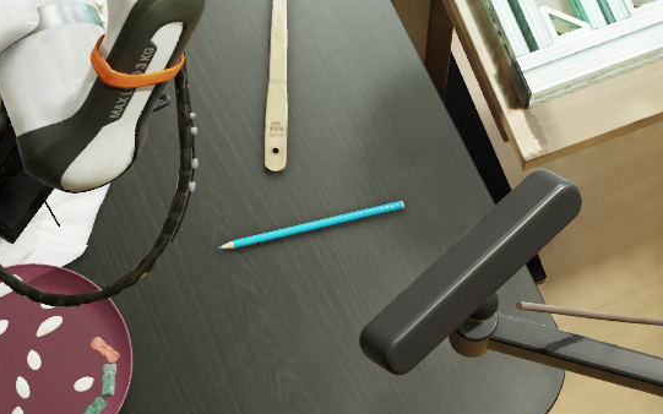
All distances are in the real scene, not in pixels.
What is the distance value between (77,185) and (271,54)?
429mm

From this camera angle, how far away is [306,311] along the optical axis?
7.299 feet

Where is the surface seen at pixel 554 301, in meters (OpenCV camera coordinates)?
(0.270, 0.115, 2.959)

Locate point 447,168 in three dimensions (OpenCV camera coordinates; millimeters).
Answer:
(108, -36, 2270)

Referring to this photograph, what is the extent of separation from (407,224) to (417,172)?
52 millimetres

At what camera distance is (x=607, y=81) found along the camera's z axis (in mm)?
2242

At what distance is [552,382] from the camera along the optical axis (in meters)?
2.204

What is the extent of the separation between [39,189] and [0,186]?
0.033m

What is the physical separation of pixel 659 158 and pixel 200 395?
999 millimetres

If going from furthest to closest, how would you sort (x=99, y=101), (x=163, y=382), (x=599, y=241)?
1. (x=599, y=241)
2. (x=163, y=382)
3. (x=99, y=101)

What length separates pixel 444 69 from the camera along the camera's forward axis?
270.7cm

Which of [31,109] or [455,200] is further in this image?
[455,200]

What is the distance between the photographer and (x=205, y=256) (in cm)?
224.1

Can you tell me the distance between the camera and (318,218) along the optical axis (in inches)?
88.73

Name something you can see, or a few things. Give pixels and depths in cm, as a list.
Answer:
- red gummy candy (99, 346): 220.3 cm
- blue rod (365, 213): 224.8 cm
- green sweet (96, 407): 218.4 cm

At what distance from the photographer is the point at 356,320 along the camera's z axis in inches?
87.49

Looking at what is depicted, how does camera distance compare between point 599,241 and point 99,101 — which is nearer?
point 99,101

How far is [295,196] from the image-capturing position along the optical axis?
2.261 m
